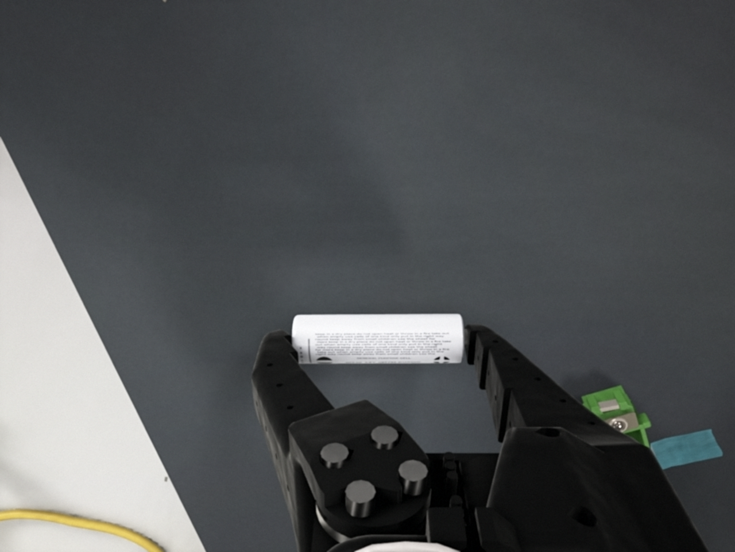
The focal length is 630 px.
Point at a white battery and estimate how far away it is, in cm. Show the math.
Position in the image: (433, 345)
Endpoints: (292, 338), (467, 338)
Span in pixels = 467 - 292 = 175 px
Physical span ≈ 5.0 cm
Distance from the camera = focal length · physical span / span in pixels = 630 · 5.0 / 175 = 18.0 cm
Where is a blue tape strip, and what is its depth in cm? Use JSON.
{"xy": [695, 452], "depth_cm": 24.8}
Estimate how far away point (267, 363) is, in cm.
16.2
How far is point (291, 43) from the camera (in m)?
0.18
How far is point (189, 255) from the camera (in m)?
0.21
